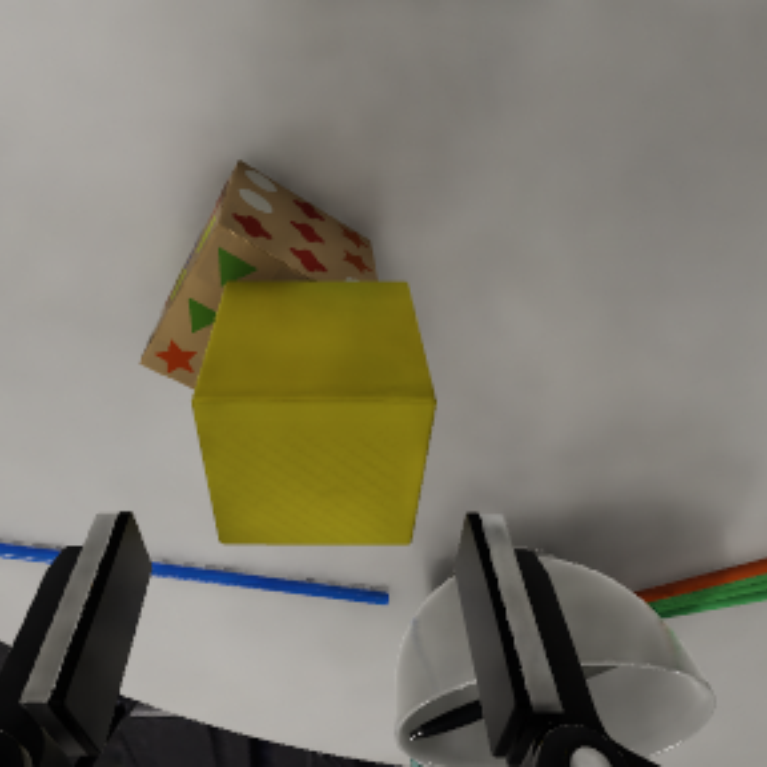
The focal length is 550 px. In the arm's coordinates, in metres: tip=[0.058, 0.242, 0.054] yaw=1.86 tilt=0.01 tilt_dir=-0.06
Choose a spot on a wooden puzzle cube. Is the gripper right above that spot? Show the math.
Wooden puzzle cube: at (291, 243)
Where the gripper would land: (299, 497)
Offset right in the image ≈ -0.004 m
Offset up in the image ≈ 0.033 m
Image right, in the arm's axes = (cos(yaw), sin(yaw)) = (cos(1.86), sin(1.86)) = (-0.285, 0.958)
Image up, in the arm's axes = (-sin(yaw), cos(yaw)) = (-0.958, -0.285)
Move = offset right × image right + offset up × image up = -0.004 × (-0.285, 0.958) + 0.033 × (-0.958, -0.285) = (-0.030, -0.013) m
Goal = tip + move = (0.058, 0.242) + (-0.030, -0.013) = (0.028, 0.229) m
Length of the move = √((-0.030)² + (-0.013)²) = 0.033 m
Lined up (within 0.02 m)? 0.033 ≥ 0.02, so no
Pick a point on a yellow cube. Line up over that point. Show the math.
Yellow cube: at (310, 374)
Where the gripper would land: (299, 497)
Offset right in the image ≈ 0.003 m
Offset up in the image ≈ 0.030 m
Image right, in the arm's axes = (cos(yaw), sin(yaw)) = (cos(1.86), sin(1.86)) = (-0.285, 0.958)
Image up, in the arm's axes = (-sin(yaw), cos(yaw)) = (-0.958, -0.285)
Move = offset right × image right + offset up × image up = 0.003 × (-0.285, 0.958) + 0.030 × (-0.958, -0.285) = (-0.030, -0.006) m
Goal = tip + move = (0.058, 0.242) + (-0.030, -0.006) = (0.028, 0.236) m
Length of the move = √((-0.030)² + (-0.006)²) = 0.031 m
Lined up already (within 0.02 m)? 0.031 ≥ 0.02, so no
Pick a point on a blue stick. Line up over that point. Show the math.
Blue stick: at (238, 579)
Where the gripper would land: (299, 497)
Offset right in the image ≈ -0.046 m
Offset up in the image ≈ -0.196 m
Image right, in the arm's axes = (cos(yaw), sin(yaw)) = (cos(1.86), sin(1.86)) = (-0.285, 0.958)
Image up, in the arm's axes = (-sin(yaw), cos(yaw)) = (-0.958, -0.285)
Move = offset right × image right + offset up × image up = -0.046 × (-0.285, 0.958) + (-0.196) × (-0.958, -0.285) = (0.201, 0.012) m
Goal = tip + move = (0.058, 0.242) + (0.201, 0.012) = (0.259, 0.254) m
Length of the move = √(0.201² + 0.012²) = 0.201 m
Lined up already (within 0.02 m)? 0.201 ≥ 0.02, so no
